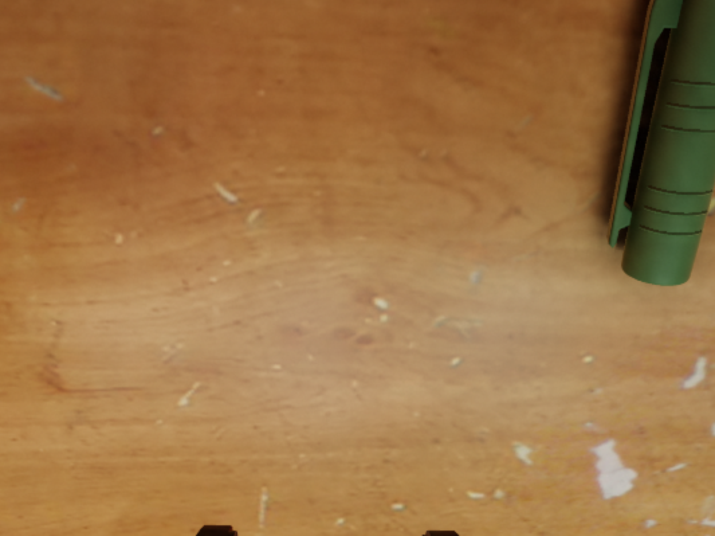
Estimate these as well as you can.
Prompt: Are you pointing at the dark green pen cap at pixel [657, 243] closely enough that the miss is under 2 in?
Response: no

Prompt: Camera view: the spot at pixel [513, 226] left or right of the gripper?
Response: Easy: right.

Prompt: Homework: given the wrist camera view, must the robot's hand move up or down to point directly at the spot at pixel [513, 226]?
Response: Up in the wrist-cam view.

